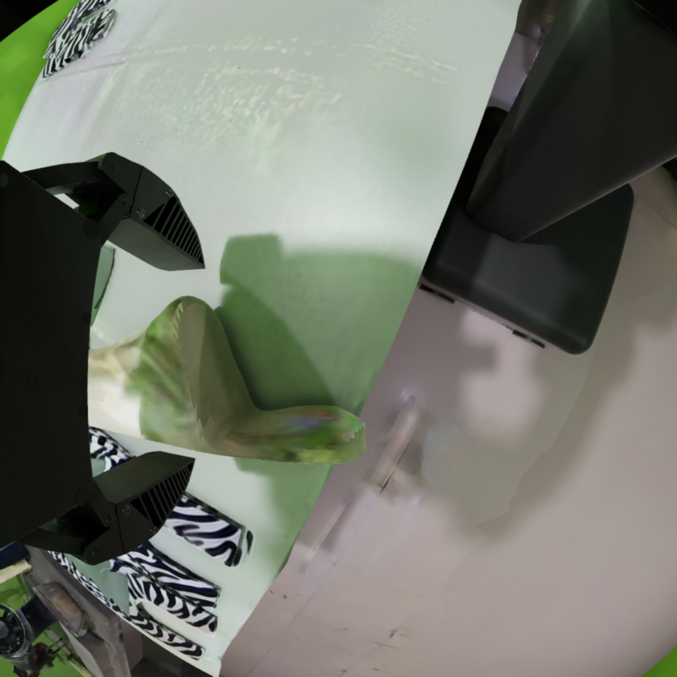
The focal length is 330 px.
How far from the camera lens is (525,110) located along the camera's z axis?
9.82 inches

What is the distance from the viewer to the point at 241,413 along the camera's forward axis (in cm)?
18.0

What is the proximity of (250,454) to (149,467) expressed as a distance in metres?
0.050

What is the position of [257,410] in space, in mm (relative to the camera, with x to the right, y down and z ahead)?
(-49, 44, 194)

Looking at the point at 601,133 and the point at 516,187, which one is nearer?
the point at 601,133

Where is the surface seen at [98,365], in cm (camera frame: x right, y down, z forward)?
(-14.2, 1.6, 16.1)

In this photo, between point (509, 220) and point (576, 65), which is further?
point (509, 220)

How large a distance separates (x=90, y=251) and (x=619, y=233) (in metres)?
0.877

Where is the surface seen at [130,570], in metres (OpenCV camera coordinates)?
(-0.231, 0.259, 0.255)

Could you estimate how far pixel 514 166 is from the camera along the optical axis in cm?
33.0

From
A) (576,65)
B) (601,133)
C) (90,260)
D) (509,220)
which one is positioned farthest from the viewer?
(509,220)

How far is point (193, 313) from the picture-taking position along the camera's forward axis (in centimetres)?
16.5

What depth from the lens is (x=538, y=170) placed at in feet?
1.004

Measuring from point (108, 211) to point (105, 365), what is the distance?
112 mm

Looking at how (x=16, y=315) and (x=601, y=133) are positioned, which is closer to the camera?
(x=16, y=315)

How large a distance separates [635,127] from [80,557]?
16.00 inches

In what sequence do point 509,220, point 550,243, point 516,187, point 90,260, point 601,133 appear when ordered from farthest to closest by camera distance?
point 550,243 → point 509,220 → point 516,187 → point 601,133 → point 90,260

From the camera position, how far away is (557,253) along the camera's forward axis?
0.581 metres

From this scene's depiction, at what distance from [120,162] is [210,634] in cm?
43.3

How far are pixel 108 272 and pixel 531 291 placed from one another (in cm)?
69.8

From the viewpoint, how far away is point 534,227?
468mm

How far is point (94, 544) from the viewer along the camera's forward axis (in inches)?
2.92

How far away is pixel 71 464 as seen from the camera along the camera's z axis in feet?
0.198
